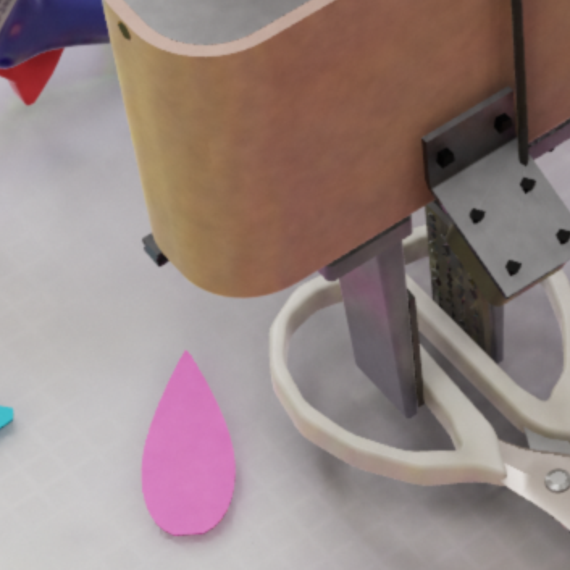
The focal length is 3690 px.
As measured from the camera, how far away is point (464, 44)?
902 millimetres

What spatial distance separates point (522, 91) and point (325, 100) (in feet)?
0.204

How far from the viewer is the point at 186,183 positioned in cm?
89.2

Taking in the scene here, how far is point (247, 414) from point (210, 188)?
0.171 metres

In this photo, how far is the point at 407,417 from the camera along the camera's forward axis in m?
1.022

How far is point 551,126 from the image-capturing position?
95.0 centimetres

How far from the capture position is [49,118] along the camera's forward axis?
1.126m

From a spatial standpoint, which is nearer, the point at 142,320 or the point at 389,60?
the point at 389,60

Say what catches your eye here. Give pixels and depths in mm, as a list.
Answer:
- white scissors (473, 459): 1000 mm

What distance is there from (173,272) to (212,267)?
0.169 metres

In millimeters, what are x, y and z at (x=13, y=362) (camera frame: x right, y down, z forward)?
(-79, 22, 1069)

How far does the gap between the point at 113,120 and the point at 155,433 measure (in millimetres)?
122

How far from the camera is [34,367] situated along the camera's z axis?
42.02 inches

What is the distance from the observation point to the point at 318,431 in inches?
39.80

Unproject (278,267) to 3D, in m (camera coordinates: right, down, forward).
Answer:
(-0.002, -0.004, 0.917)

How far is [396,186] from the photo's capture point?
925mm
